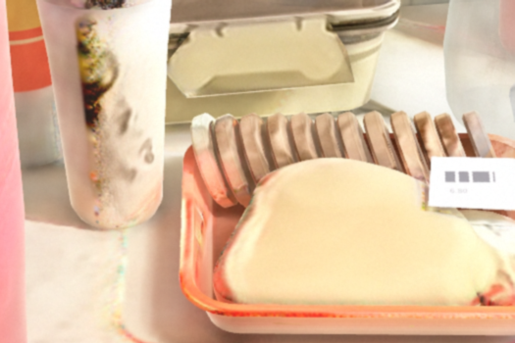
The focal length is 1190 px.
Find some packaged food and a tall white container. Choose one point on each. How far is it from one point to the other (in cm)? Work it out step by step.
Packaged food: pixel (296, 189), depth: about 68.7 cm
Tall white container: pixel (118, 81), depth: about 67.0 cm
Offset across the image: about 11.9 cm
Depth offset = 68.7 - 67.0 = 1.7 cm
Total distance = sqrt(offset across the image^2 + depth offset^2) = sqrt(11.9^2 + 1.7^2) = 12.0 cm
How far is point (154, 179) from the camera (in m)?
0.729
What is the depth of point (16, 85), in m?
0.761
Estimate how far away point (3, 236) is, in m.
0.481
